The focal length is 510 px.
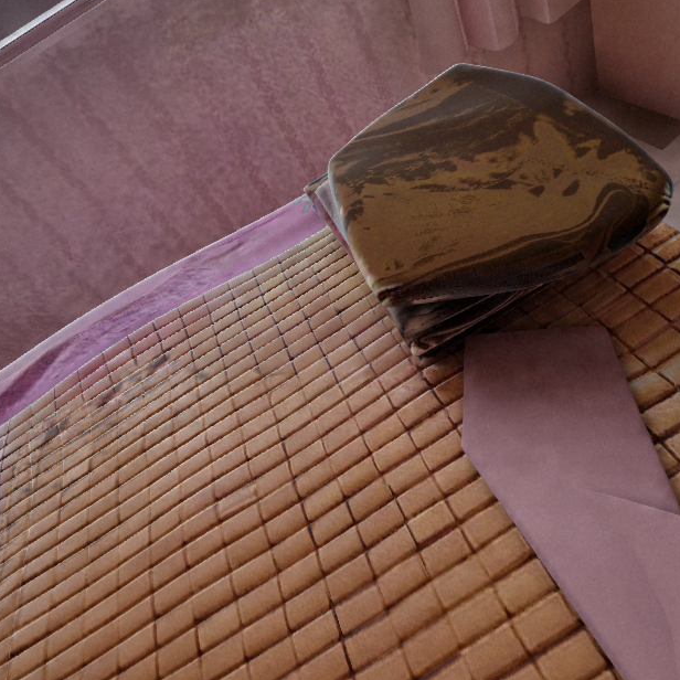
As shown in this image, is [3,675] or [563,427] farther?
[3,675]

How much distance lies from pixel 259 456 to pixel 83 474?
23.0cm

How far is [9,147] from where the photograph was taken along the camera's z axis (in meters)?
1.075

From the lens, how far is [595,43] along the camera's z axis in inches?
53.32

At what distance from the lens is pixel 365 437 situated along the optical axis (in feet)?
1.461

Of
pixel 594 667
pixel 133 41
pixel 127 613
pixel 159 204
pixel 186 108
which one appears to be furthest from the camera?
pixel 159 204

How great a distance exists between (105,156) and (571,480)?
3.833ft

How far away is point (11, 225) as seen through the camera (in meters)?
1.173

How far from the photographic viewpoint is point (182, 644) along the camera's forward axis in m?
0.408

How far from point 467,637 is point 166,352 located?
0.461 m

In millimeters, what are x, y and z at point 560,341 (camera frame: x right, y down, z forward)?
(176, 1, 409)

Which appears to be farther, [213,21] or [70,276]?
[70,276]

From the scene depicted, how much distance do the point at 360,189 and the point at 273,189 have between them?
904 mm

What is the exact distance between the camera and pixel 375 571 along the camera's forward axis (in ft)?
1.238

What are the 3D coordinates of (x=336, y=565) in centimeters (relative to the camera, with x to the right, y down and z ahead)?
(-0.3, 16.8, 39.4)

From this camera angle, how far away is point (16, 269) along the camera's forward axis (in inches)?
48.73

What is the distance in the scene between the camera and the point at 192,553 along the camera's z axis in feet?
1.483
